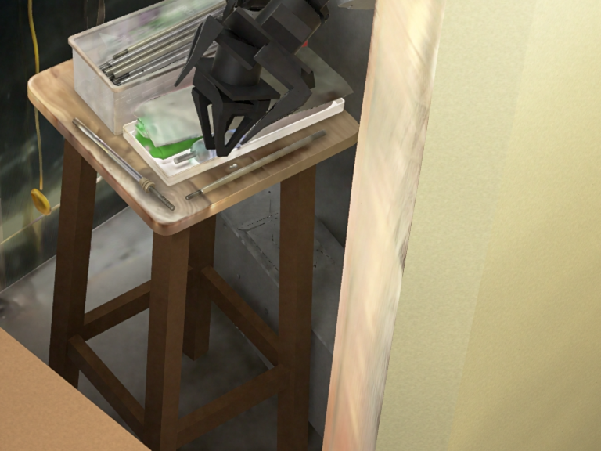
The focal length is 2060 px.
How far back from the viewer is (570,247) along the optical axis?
2.514 m

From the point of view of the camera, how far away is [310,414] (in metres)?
3.004

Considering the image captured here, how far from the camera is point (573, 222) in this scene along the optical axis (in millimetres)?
2473

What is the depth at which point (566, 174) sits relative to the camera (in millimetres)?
2372

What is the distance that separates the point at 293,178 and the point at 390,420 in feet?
1.099

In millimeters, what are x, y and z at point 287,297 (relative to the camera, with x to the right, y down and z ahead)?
(-17, 97, 2786)

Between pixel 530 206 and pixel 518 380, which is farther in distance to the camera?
pixel 518 380

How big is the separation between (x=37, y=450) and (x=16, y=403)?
0.208ft

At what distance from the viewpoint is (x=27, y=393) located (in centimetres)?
208.4

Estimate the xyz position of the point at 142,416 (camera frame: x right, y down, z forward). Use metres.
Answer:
(-0.216, 0.261, 2.810)

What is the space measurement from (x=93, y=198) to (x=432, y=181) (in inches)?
25.13

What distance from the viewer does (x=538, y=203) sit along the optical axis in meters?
2.360

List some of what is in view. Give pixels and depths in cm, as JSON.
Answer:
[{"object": "silver rod", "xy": [148, 186], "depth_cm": 245.1}]

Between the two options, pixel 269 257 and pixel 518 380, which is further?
pixel 269 257

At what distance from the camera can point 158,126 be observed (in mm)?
2481

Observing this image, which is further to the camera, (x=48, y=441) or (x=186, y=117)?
(x=186, y=117)

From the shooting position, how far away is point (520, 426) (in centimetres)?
274.5

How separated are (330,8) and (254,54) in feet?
1.879
